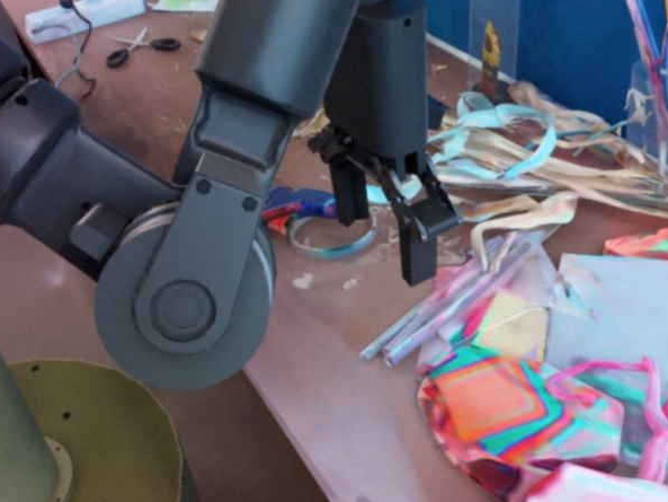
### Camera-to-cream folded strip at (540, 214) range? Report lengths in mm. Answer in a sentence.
The distance between the camera and the cream folded strip at (540, 214) comes out to 783 mm.

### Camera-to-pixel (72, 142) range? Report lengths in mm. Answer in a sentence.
The distance between the camera and pixel (72, 142) comes out to 353 mm.

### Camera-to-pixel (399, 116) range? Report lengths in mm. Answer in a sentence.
The distance between the camera and pixel (399, 116) comes out to 504 mm.

